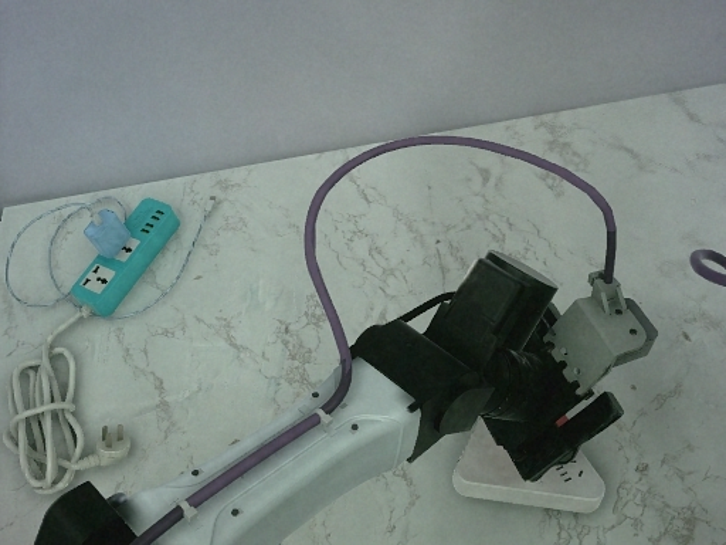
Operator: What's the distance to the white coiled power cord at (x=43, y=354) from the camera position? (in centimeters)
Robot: about 93.9 centimeters
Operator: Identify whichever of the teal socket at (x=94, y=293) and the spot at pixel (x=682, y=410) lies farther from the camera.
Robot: the teal socket at (x=94, y=293)
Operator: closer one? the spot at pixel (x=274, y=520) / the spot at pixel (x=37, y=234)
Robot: the spot at pixel (x=274, y=520)
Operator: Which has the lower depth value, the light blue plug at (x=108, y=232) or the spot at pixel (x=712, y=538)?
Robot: the spot at pixel (x=712, y=538)
